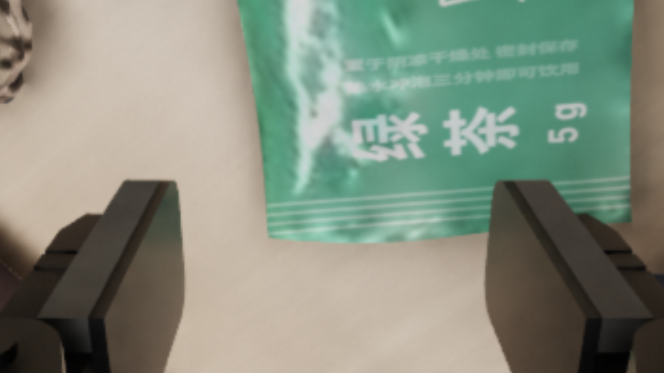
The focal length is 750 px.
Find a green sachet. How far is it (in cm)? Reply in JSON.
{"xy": [493, 16], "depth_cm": 16.3}
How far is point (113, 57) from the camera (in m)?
0.174
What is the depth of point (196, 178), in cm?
18.5
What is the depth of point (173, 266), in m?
0.105
